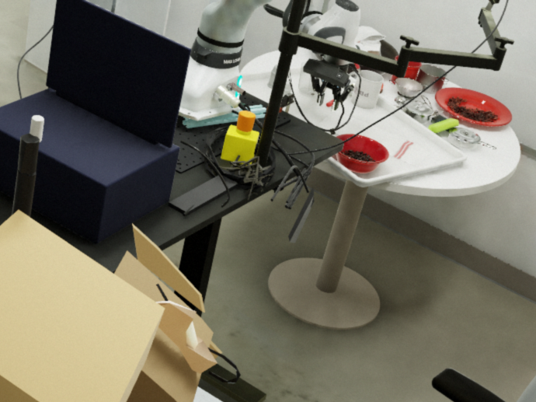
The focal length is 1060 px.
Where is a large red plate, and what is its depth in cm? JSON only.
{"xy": [492, 103], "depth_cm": 351.2}
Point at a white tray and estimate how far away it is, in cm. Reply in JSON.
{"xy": [437, 148], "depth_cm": 316.5}
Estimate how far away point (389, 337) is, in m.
3.558
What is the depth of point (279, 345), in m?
3.392
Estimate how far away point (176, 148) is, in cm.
217.0
